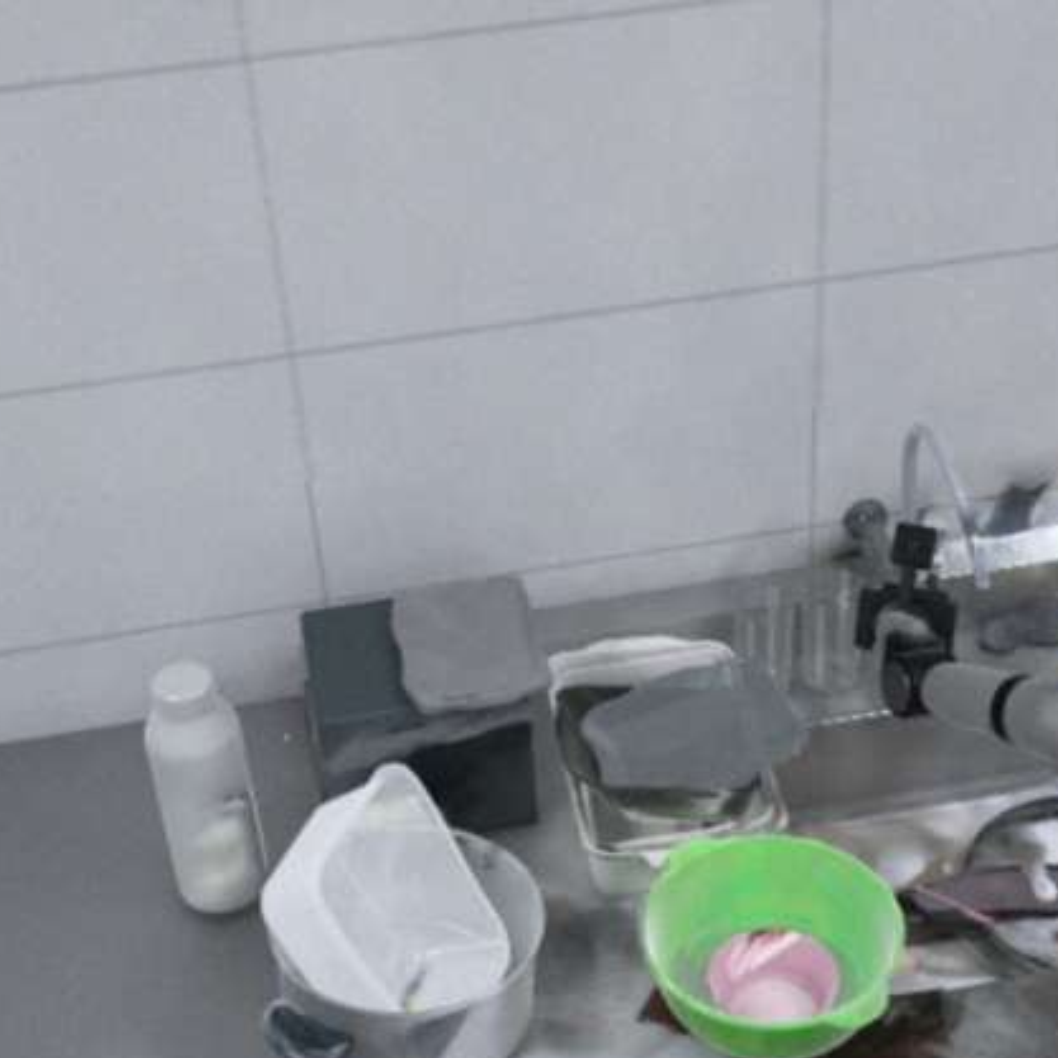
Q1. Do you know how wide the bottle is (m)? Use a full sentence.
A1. The width across the bottle works out to 0.09 m.

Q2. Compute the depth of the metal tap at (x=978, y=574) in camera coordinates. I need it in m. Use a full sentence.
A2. The distance from the camera to the metal tap at (x=978, y=574) comes out to 2.09 m.

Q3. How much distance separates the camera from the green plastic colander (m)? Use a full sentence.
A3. The range from the camera to the green plastic colander is 2.05 m.

